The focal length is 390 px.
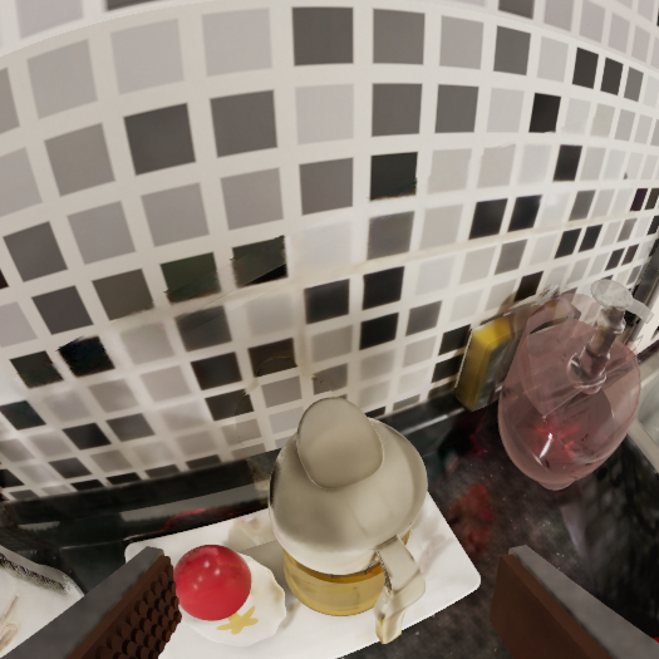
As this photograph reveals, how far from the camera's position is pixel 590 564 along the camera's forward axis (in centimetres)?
23.8

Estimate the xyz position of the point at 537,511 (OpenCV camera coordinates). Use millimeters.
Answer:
(182, 163, 283)

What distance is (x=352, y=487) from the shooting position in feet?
0.427

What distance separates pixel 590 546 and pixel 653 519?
85 millimetres

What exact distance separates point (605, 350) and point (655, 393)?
42.6 centimetres

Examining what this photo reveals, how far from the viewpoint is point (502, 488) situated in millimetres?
303

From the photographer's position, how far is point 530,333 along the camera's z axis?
25.8 cm

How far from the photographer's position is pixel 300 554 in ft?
0.423

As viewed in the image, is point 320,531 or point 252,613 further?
point 252,613

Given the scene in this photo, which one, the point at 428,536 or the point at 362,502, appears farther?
the point at 428,536

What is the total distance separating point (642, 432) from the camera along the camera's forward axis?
0.322 m

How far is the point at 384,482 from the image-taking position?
132 millimetres

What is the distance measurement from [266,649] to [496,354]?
27.1 centimetres

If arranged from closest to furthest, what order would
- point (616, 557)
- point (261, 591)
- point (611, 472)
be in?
point (261, 591), point (616, 557), point (611, 472)

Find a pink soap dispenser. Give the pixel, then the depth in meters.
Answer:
(555, 446), 0.221 meters

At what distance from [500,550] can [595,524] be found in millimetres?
101

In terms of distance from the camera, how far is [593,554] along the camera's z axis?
0.244m

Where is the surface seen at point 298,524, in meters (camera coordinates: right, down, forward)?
(-0.011, 0.067, 0.123)
